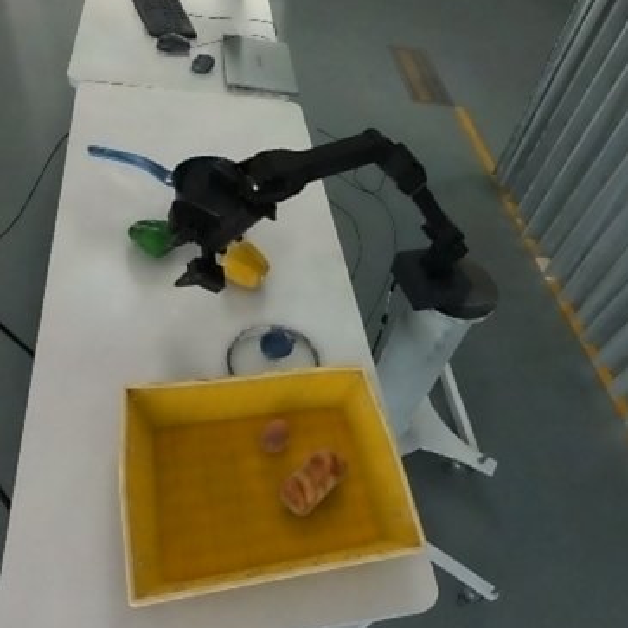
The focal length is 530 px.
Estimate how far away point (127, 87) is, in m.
1.430
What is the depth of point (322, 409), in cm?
93.5
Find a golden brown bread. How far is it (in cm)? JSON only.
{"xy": [331, 461], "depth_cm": 82.6}
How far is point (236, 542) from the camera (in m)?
0.771
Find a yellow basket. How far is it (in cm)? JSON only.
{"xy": [206, 466], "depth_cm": 83.0}
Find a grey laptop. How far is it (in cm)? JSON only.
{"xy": [244, 73], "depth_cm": 156.6}
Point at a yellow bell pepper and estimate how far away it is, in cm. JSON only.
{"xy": [241, 256], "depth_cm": 104.0}
